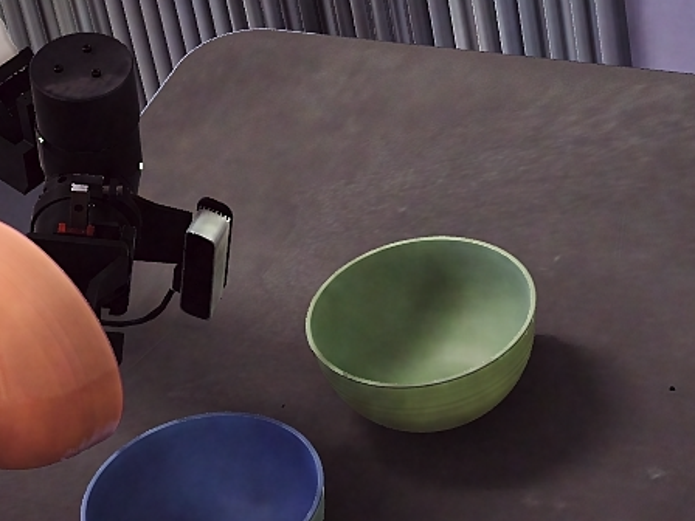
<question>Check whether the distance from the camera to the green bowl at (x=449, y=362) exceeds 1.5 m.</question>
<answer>Yes</answer>
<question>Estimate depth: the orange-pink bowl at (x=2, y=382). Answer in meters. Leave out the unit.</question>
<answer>1.51</answer>
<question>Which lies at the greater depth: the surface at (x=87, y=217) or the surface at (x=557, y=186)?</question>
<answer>surface at (x=557, y=186)</answer>
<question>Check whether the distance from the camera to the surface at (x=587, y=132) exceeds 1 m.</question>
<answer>Yes</answer>
